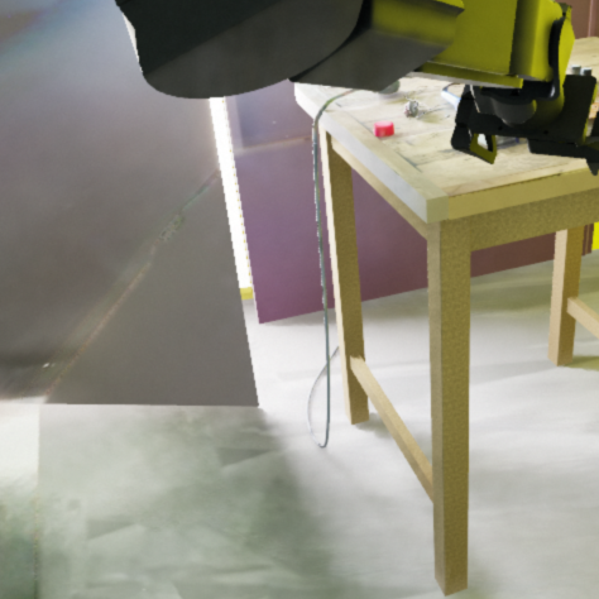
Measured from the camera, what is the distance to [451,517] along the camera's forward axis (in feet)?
4.11

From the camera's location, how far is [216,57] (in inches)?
13.49

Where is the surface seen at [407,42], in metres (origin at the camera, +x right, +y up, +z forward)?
(0.057, 0.134, 0.392)

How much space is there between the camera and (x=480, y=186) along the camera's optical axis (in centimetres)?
93.7

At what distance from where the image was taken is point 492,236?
1.02 meters

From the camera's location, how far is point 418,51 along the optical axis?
409 millimetres

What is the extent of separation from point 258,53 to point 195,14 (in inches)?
1.68

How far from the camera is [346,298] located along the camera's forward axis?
5.243 ft

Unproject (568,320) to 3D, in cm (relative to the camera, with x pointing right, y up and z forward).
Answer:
(65.0, -4.9, 180.2)

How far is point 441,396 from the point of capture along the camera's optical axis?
112.2 cm

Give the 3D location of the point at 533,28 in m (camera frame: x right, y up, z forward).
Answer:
(0.163, 0.189, 0.515)

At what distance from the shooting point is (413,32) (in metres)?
0.39

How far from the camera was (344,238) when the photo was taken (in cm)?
152.8
